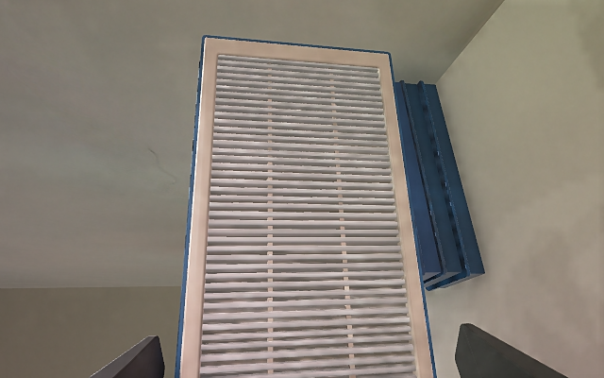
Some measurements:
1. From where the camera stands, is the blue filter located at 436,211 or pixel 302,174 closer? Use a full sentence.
In the depth comparison of the blue filter located at 436,211 and pixel 302,174, the closer one is pixel 302,174.
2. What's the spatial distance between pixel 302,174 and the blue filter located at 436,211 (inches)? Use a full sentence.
distance from pixel 302,174 to the blue filter located at 436,211 is roughly 8.5 inches
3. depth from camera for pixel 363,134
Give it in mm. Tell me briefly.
Pixel 363,134 lies at roughly 141 millimetres from the camera.
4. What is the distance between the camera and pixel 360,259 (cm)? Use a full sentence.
In this image, the depth of pixel 360,259 is roughly 12.4 centimetres.
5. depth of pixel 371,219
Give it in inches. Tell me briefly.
The camera sees pixel 371,219 at a depth of 5.2 inches.
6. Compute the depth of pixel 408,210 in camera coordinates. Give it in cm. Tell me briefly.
From the lens, pixel 408,210 is about 13.2 centimetres away.
